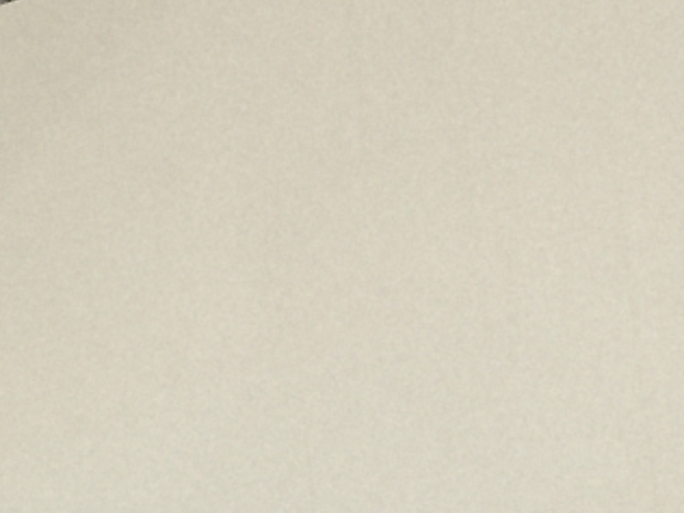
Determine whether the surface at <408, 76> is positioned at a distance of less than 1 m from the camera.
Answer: No.
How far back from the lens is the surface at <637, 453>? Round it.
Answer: It's roughly 2.4 m from the lens.
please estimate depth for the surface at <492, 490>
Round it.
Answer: 2.4 m from the camera.
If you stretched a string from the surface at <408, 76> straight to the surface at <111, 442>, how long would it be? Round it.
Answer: Straight line: 0.2 m.
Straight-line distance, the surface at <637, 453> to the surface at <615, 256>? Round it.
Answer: Estimated: 0.1 m.
